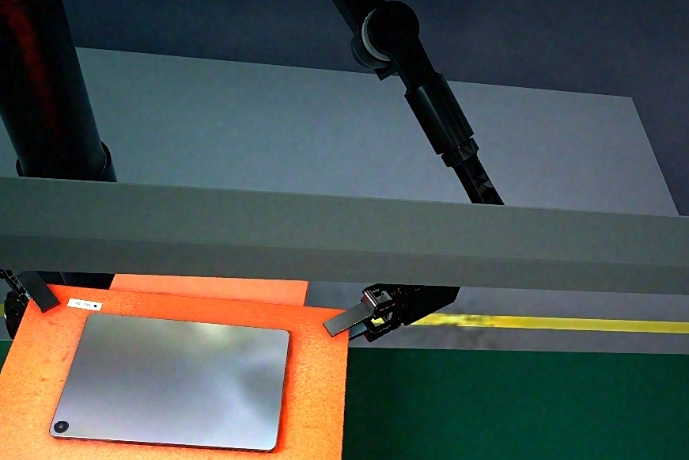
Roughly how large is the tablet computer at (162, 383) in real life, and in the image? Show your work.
Real size ≈ 25.2 cm
Edges: (67, 375), (283, 394)
Size in pixels = √((283 - 67)² + (394 - 375)²) = 217 px
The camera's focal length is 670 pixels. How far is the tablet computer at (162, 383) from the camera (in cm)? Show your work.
Depth = focal length × real size / size in pixels = 670 × 25.2 / 217 = 77.8 cm
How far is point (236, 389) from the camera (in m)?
0.811
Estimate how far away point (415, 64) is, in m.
0.990
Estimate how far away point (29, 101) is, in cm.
101.7
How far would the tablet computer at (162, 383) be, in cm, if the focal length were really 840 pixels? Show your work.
Depth = focal length × real size / size in pixels = 840 × 25.2 / 217 = 97.5 cm
